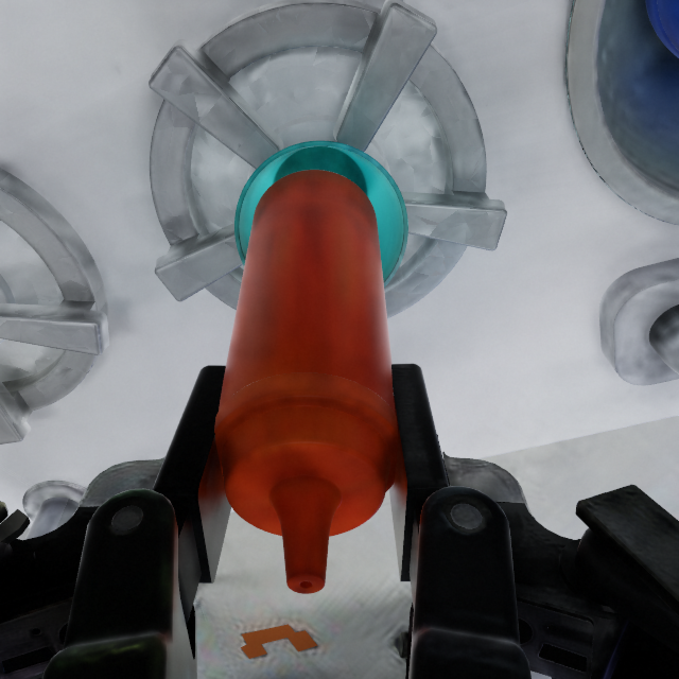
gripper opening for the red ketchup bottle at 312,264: 3.1 centimeters
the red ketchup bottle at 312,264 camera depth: 12.6 centimeters
